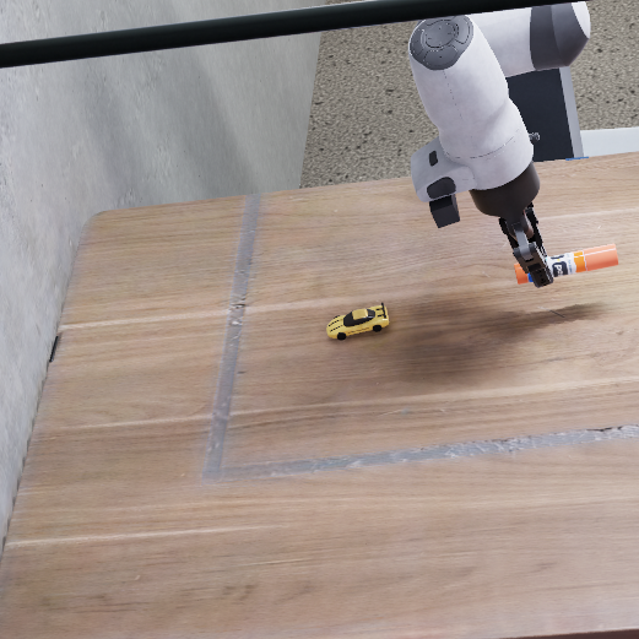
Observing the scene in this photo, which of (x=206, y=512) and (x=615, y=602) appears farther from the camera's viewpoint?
(x=206, y=512)

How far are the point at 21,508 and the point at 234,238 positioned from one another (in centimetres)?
46.8

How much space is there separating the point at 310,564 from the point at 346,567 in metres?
0.039

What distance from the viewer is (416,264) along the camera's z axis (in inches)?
97.79

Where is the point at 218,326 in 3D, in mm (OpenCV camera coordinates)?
(-119, 9, 2477)

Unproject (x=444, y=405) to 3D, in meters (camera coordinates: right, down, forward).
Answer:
(0.138, 0.094, 2.301)

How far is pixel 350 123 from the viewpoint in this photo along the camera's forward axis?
13.634 feet

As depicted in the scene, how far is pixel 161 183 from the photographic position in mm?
3077

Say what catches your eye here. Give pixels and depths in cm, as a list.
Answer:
- orange cylinder (608, 254): 231.2 cm
- glue stick (563, 260): 231.7 cm
- yellow toy car (342, 330): 240.8 cm

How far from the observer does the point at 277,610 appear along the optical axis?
213.6 centimetres

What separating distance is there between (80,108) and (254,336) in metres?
0.469

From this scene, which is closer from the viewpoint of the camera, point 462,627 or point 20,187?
point 462,627

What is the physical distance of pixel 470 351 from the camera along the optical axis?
92.72 inches

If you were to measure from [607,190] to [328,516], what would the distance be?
575 millimetres

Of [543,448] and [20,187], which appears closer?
[543,448]

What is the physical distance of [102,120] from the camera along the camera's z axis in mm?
2820

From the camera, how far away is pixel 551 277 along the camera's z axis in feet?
7.595

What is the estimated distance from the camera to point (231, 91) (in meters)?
3.563
